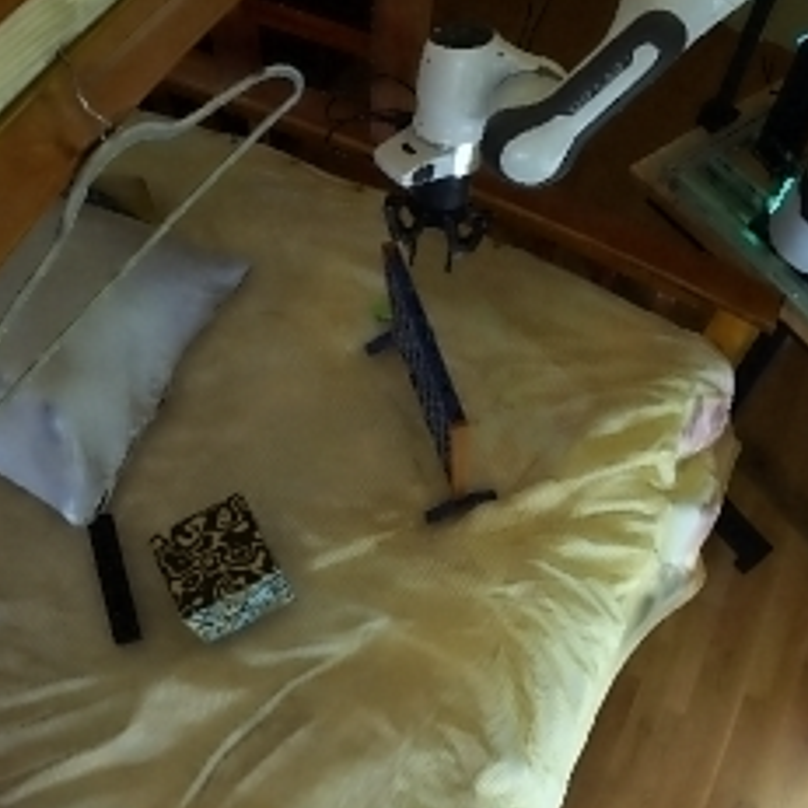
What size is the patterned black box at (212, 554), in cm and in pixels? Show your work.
Physical size ≈ 14.5 cm
Edges: (192, 514), (246, 621)
Size in the image = √((246 − 192)² + (621 − 514)²) = 120 px
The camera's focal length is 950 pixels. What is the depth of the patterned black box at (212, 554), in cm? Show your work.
Depth = focal length × physical size ÷ size in the image = 950 × 14.5 ÷ 120 = 114.8 cm
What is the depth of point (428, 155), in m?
1.04
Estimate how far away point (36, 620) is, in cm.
114.3
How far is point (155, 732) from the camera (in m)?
1.09
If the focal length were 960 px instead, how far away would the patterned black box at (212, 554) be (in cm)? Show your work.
Depth = focal length × physical size ÷ size in the image = 960 × 14.5 ÷ 120 = 116.0 cm
